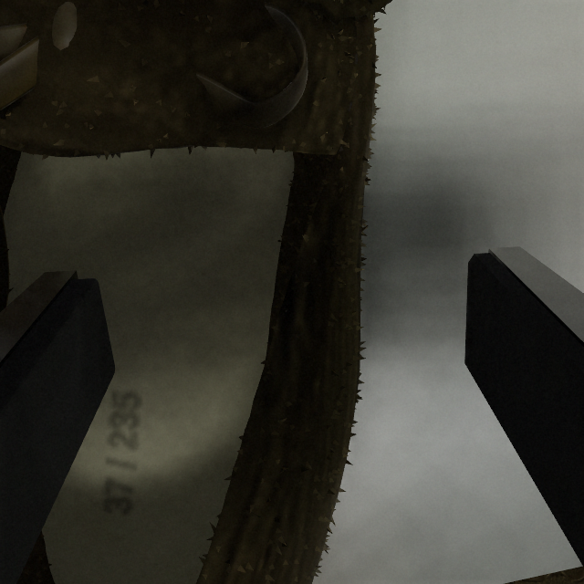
[request] What's the camera's distance to pixel (15, 383) (inches)?
[reply] 2.0 inches
[request] How far apart are pixel (484, 374) and pixel (402, 163) in real space, point to point (inches)?
[reply] 3.9 inches
[request] Give the depth of pixel (577, 173) relative to the camera. I need it in inches.
[reply] 6.1 inches
